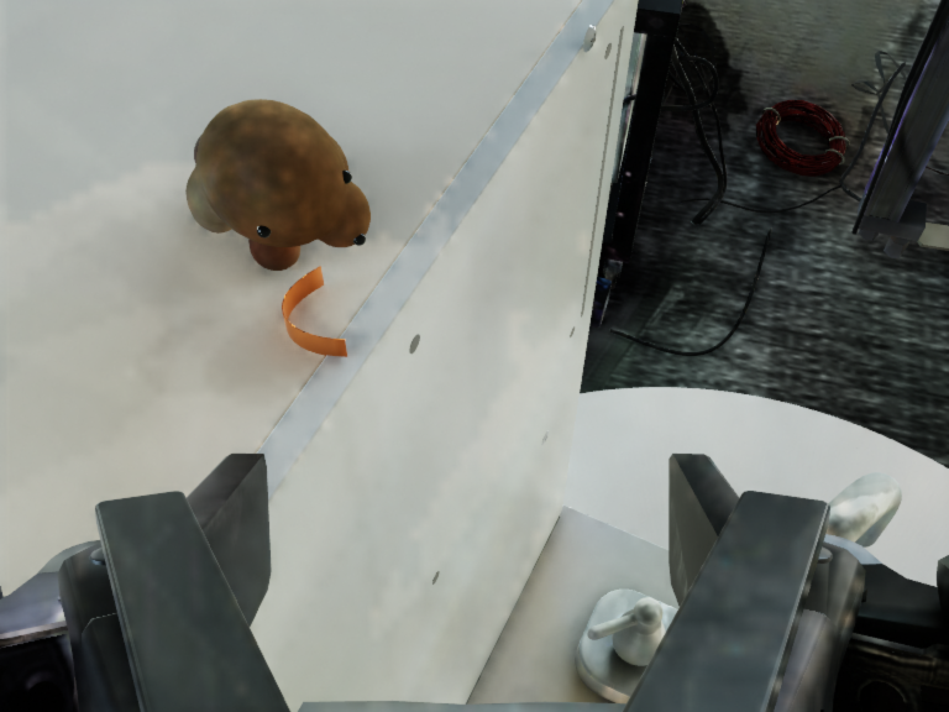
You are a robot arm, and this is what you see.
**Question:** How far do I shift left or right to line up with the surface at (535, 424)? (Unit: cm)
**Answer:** right by 2.8 cm

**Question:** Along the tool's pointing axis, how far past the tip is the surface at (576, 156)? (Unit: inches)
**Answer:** 7.4 in

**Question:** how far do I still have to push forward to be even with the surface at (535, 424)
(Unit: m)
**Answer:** 0.272 m

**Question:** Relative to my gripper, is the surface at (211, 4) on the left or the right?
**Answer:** left

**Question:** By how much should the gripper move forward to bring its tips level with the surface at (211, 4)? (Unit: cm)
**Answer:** 16.9 cm

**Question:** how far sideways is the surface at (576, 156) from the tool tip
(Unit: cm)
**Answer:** right by 3.5 cm

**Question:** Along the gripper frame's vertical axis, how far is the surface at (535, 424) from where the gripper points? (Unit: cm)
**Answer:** down by 6.8 cm

